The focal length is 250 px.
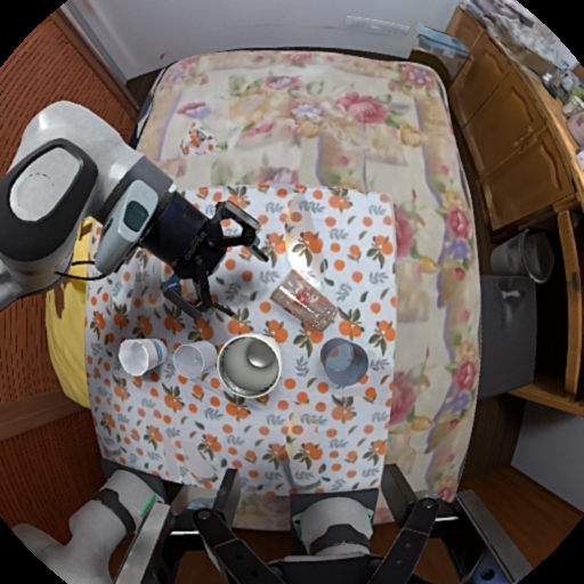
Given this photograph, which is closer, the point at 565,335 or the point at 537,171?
the point at 537,171

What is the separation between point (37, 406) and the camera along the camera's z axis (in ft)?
1.753

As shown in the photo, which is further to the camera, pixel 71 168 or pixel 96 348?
pixel 96 348

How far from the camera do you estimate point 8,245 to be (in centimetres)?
9.8

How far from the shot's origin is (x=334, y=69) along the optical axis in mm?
817

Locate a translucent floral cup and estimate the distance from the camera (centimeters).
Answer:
[291, 300], 40.6 centimeters

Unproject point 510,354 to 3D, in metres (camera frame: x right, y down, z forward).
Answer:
(0.909, 0.259, 0.757)

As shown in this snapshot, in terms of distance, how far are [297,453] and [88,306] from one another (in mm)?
582

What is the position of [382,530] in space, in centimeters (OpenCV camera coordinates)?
(36.3, 95.6, 64.6)

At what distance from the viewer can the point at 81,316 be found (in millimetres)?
561

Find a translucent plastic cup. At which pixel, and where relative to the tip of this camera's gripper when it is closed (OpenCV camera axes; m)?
(207, 357), offset (-0.154, -0.001, 0.267)

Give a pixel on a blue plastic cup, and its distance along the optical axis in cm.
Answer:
[347,365], 45.0 cm

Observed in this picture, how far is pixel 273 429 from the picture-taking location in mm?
445

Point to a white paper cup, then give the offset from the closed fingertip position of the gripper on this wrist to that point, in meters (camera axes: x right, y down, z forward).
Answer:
[142,361], offset (-0.313, 0.028, 0.304)

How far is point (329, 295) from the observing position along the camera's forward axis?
18.31 inches

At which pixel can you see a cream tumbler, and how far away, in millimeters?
[250, 353], 447 millimeters

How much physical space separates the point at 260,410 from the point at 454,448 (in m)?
0.762

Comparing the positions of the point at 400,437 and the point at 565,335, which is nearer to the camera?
the point at 400,437

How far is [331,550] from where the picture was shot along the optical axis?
27.0 centimetres

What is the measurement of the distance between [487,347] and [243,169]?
110.9 centimetres

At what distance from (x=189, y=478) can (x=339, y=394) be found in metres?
0.397

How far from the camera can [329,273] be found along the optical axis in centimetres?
46.9
